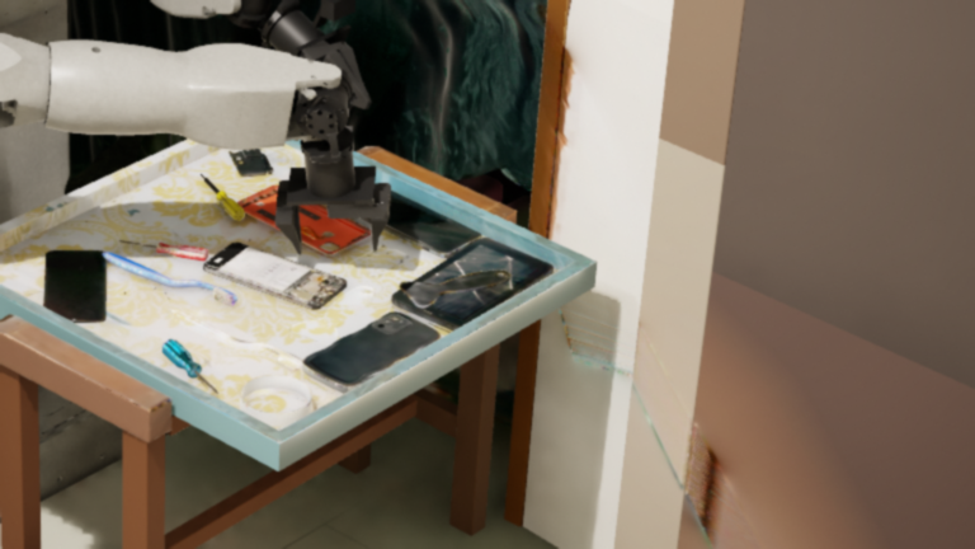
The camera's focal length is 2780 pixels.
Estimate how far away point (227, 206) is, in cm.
346.2
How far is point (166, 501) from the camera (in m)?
3.752
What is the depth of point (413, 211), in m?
3.492
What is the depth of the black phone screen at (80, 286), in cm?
322.8
